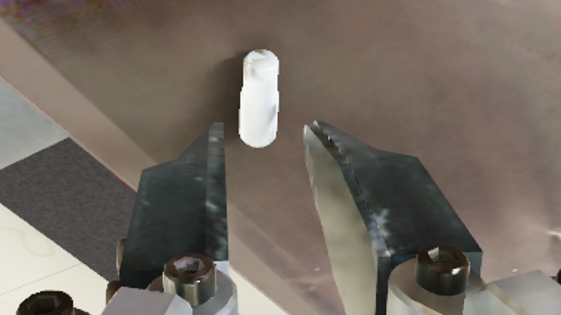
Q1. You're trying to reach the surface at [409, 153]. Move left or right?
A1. Right.

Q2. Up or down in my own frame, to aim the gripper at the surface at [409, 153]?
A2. Down.

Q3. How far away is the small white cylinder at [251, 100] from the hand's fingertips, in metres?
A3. 0.008 metres.

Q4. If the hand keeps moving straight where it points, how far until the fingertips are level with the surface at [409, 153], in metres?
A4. 0.023 metres.

